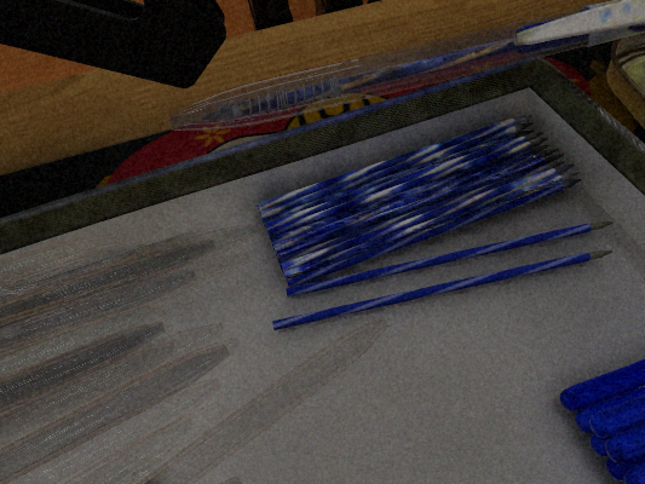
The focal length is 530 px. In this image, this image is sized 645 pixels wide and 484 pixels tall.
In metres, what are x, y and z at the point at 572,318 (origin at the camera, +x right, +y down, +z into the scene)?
(0.080, 0.024, 0.168)

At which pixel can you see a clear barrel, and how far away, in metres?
(264, 418), 0.149 metres

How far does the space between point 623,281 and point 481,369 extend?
59 mm

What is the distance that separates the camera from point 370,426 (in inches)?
6.05

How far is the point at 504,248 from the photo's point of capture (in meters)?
0.18

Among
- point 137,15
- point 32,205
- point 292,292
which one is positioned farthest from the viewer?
point 32,205

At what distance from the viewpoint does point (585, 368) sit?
6.24 inches

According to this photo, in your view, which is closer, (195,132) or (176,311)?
(176,311)

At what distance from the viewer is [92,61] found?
0.10 meters

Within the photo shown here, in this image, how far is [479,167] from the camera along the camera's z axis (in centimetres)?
20.6

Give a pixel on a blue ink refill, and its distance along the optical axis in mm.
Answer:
(327, 284), 181 mm

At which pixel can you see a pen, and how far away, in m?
(295,99), 0.117 m

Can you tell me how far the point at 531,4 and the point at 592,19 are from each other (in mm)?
191

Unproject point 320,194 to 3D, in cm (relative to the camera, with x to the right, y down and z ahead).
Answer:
(-0.1, -1.8, 20.3)

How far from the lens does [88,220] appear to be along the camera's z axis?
186 mm

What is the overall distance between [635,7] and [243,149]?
0.12 meters

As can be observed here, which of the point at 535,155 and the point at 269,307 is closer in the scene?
the point at 269,307

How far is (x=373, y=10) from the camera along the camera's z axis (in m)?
0.30

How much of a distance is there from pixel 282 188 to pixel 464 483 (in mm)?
119

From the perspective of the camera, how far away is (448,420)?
6.02 inches
